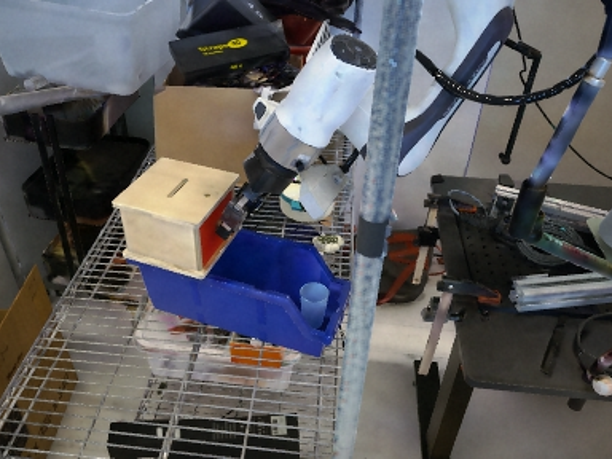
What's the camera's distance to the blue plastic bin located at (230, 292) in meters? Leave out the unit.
0.89
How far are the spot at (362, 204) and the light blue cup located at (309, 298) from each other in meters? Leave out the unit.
0.53
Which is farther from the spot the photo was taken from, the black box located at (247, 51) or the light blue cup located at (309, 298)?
black box
